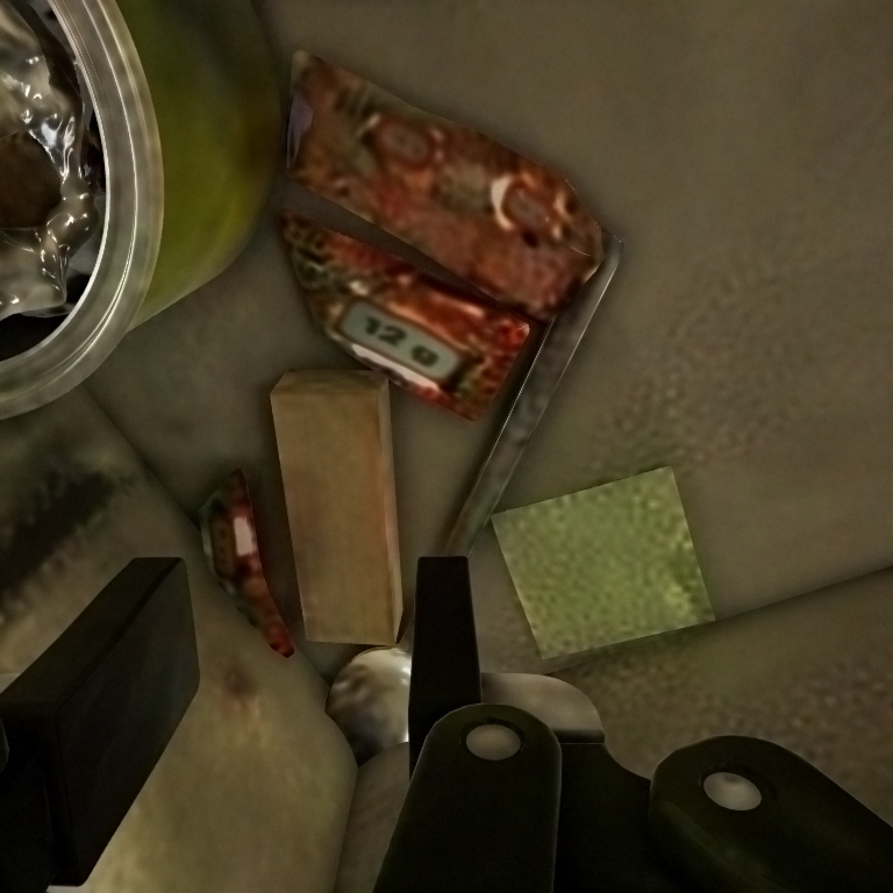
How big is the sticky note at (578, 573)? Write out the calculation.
Physical span ≈ 4.8 cm
Edges: (516, 591), (691, 542)
Span in pixels = √((691 − 516)² + (591 − 542)²) = 182 px
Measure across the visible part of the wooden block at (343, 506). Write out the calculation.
Physical span ≈ 2.7 cm
Edges: (287, 510), (396, 503)
Span in pixels = √((396 − 287)² + (510 − 503)²) = 109 px
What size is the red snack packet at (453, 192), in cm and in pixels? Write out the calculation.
Physical span ≈ 7.0 cm
Edges: (289, 96), (591, 274)
Span in pixels = √((591 − 289)² + (274 − 96)²) = 351 px
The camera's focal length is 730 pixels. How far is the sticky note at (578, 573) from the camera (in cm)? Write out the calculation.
Distance from the camera = focal length × physical span ÷ span in pixels = 730 × 4.8 ÷ 182 = 19.3 cm
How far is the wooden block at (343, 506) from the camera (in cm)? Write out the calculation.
Distance from the camera = focal length × physical span ÷ span in pixels = 730 × 2.7 ÷ 109 = 18.1 cm
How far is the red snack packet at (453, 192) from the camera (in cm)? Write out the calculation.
Distance from the camera = focal length × physical span ÷ span in pixels = 730 × 7.0 ÷ 351 = 14.6 cm
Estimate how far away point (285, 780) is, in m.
0.19
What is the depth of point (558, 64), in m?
0.14
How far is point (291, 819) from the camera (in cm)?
19.0
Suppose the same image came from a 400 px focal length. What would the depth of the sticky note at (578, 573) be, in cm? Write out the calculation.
Distance from the camera = focal length × physical span ÷ span in pixels = 400 × 4.8 ÷ 182 = 10.5 cm
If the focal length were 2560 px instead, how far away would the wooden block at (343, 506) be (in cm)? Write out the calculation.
Distance from the camera = focal length × physical span ÷ span in pixels = 2560 × 2.7 ÷ 109 = 63.4 cm
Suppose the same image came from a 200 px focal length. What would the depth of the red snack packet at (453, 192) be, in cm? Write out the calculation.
Distance from the camera = focal length × physical span ÷ span in pixels = 200 × 7.0 ÷ 351 = 4.0 cm
